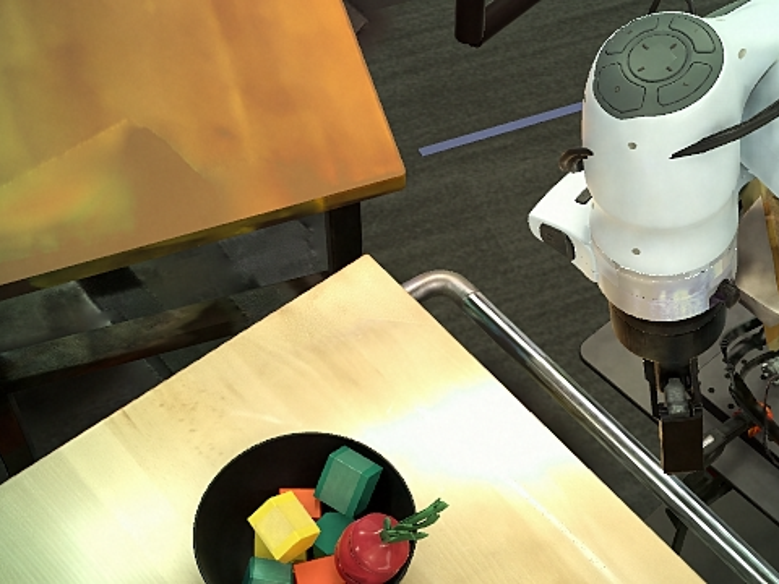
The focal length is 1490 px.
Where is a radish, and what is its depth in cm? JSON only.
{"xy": [364, 552], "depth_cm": 110.7}
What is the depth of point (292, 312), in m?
1.34
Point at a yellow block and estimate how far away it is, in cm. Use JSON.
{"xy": [279, 528], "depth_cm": 112.9}
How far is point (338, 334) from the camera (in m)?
1.33
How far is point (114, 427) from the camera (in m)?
1.26
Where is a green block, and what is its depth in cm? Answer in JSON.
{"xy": [340, 485], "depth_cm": 116.7}
